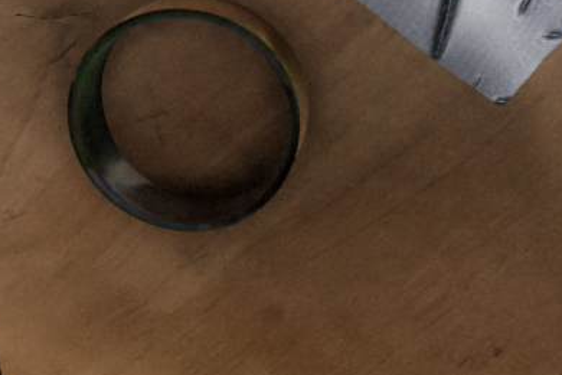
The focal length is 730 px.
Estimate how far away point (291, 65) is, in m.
0.257
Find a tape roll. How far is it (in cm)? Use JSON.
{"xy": [110, 163], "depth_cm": 27.2}
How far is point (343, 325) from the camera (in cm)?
32.6
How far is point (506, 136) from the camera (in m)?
0.286
